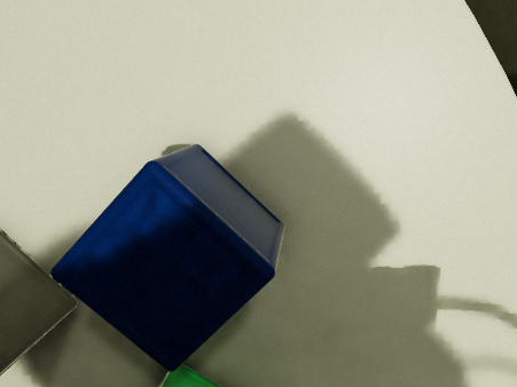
gripper aperture needed for the dark blue block at (159, 226), in cm?
6.9cm.

What depth would a depth sensor at the camera report for the dark blue block at (159, 226), in cm?
12.4cm.

